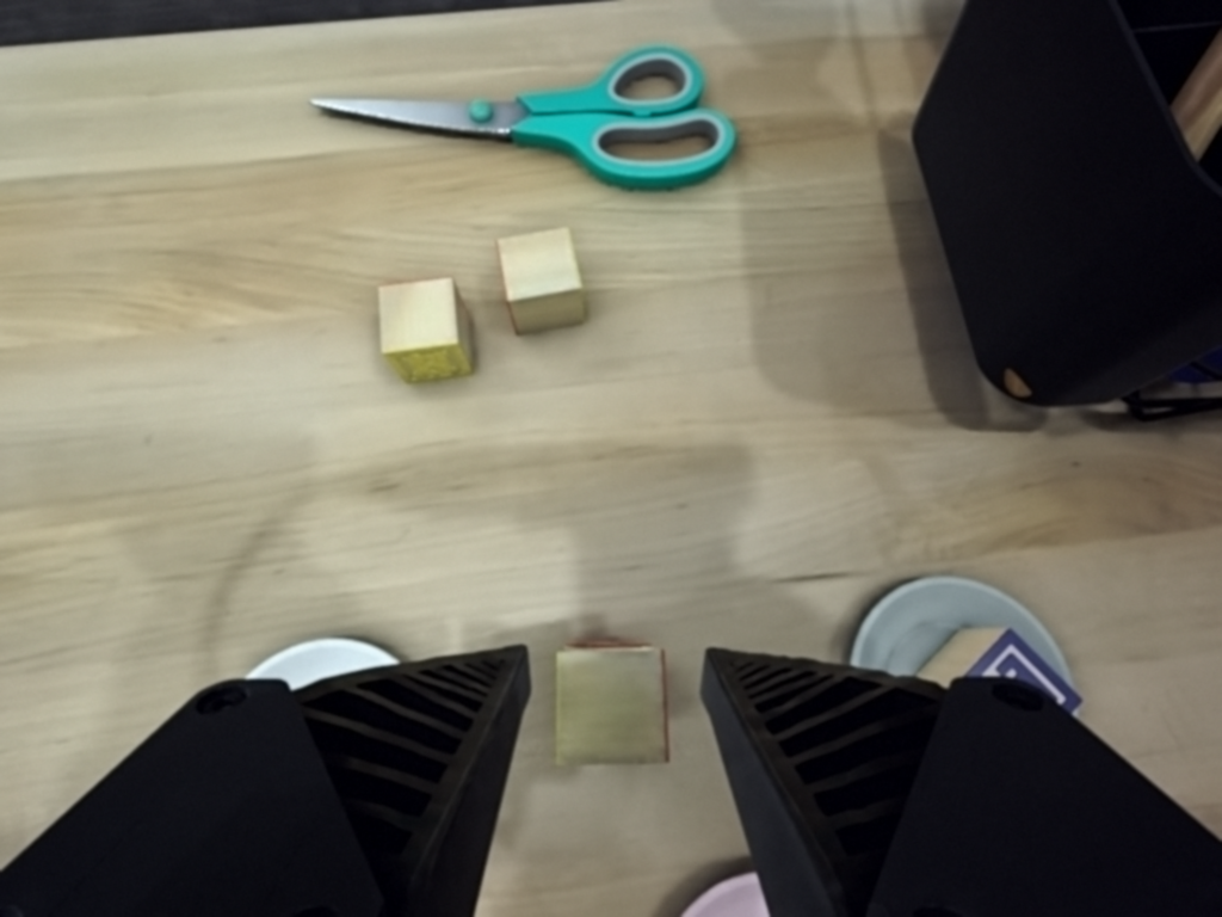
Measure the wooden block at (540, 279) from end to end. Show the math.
Actual size ≈ 4.0 cm
Edge pixels: (532, 233), (550, 330)
Size in pixels = √((550 − 532)² + (330 − 233)²) = 99 px
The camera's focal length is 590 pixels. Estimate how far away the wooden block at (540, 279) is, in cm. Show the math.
Distance from the camera = focal length × actual size ÷ size in pixels = 590 × 4.0 ÷ 99 = 23.8 cm
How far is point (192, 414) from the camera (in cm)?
24.6
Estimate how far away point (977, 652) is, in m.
0.19
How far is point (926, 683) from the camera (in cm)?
10.1
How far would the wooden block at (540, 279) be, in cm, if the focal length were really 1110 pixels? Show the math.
Distance from the camera = focal length × actual size ÷ size in pixels = 1110 × 4.0 ÷ 99 = 44.8 cm
